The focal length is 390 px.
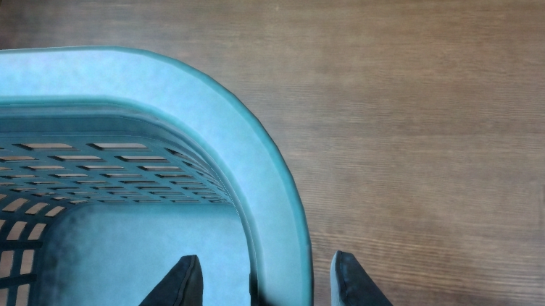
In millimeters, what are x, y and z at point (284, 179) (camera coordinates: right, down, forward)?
(3, 7, 106)

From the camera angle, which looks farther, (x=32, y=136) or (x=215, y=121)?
(x=32, y=136)

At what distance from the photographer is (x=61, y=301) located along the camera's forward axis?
36.7 cm

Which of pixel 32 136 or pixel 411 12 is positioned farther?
pixel 411 12

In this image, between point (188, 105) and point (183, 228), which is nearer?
point (188, 105)

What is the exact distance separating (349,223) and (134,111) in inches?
11.25

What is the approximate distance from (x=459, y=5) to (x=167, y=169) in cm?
34.4

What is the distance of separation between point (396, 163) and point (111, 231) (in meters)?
0.28

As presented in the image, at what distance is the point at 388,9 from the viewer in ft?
1.32

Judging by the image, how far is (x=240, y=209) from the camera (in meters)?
0.12

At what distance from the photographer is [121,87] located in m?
0.12

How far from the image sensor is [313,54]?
0.40 m

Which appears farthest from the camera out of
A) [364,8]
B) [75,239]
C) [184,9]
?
[184,9]

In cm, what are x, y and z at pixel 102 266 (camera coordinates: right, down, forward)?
(-16.3, 10.9, 36.8)

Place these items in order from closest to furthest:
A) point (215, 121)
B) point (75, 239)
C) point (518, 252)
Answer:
1. point (215, 121)
2. point (518, 252)
3. point (75, 239)

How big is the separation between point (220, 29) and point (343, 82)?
0.15 metres

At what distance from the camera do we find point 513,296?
346 millimetres

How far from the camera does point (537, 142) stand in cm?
36.4

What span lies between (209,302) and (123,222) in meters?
0.11

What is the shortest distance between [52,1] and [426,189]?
47.4 cm

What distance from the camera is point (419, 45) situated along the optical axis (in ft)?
1.29

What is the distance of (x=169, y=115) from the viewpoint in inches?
4.47

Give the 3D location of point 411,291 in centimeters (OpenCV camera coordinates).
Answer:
(12.3, 12.4, 35.6)
